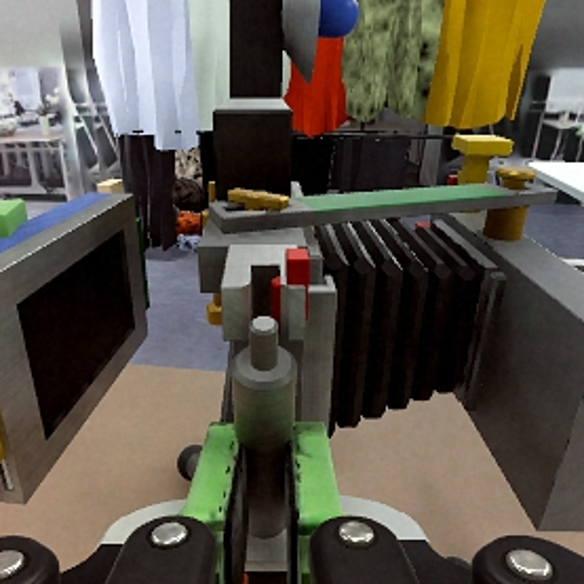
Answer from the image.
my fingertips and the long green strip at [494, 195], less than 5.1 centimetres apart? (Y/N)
N
